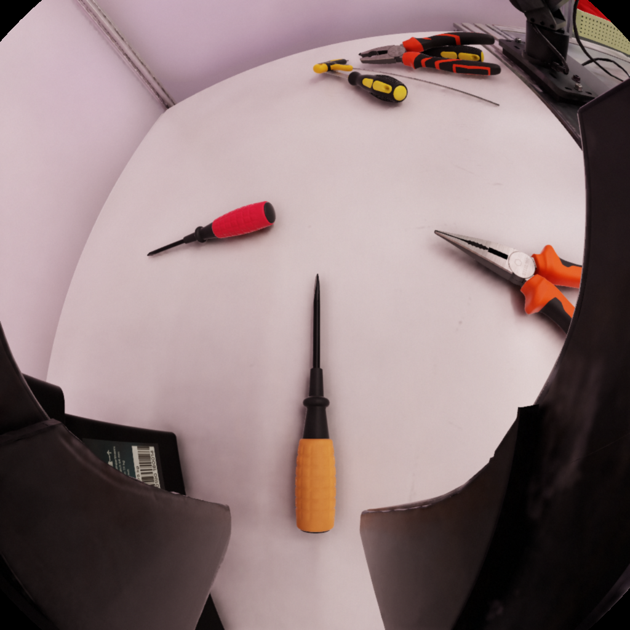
> How distant is pixel (434,243) from the red ribbed handle at (239,223)? In centimeters, please. Format: JSON
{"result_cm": 15.1}
> Depth comparison between pixel (434,243) and the orange long nose pliers at (541,297): which is farther? Format: JSON
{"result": "pixel (434,243)"}
> Which is nearer to the camera, would you say: pixel (290,283) or pixel (482,334)? Format: JSON
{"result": "pixel (482,334)"}
> does the red ribbed handle at (239,223) exceed 14 centimeters in distance from the camera
Format: JSON
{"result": true}
> how far behind pixel (376,287), depth-wise, is pixel (106,364)? In centimeters, please. Format: JSON
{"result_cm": 6.4}
